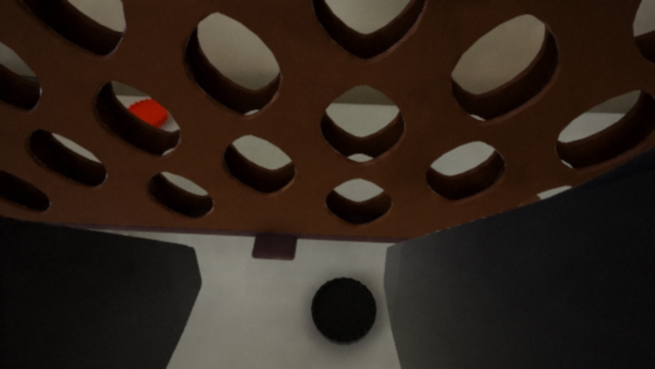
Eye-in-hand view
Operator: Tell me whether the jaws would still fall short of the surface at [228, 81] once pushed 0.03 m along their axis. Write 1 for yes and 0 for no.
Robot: 1
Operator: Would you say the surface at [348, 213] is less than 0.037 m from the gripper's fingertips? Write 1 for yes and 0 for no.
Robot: 0
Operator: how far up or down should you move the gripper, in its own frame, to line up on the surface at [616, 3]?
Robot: 0.055 m up
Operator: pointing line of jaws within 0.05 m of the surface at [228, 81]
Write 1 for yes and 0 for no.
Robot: 1
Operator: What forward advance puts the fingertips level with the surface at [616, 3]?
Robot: around 0.017 m
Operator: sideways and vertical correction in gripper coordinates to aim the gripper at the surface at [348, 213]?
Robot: 0.018 m right, 0.031 m down
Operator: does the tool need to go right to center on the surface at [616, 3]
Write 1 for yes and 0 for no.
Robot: 1
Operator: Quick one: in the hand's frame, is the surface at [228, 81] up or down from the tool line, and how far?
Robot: 0.031 m up
